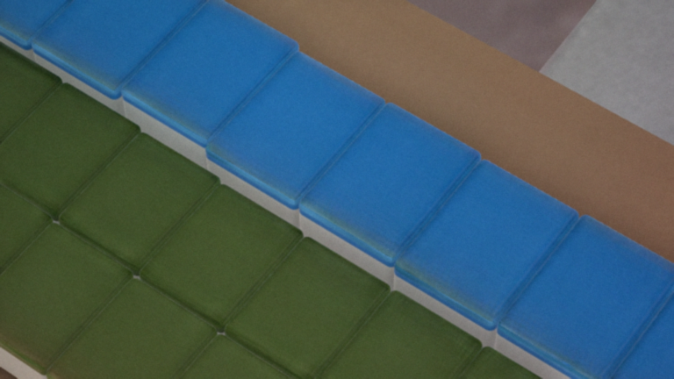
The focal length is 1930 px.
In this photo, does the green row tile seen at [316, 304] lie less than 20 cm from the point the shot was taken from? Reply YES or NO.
NO
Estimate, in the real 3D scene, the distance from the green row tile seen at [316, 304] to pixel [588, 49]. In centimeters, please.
59.9
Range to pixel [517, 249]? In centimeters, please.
50.3
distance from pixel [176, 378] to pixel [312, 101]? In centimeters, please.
9.1
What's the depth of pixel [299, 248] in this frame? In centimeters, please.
50.7
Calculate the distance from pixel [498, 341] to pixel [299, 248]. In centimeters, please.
5.7
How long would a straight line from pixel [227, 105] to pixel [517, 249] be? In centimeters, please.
9.1
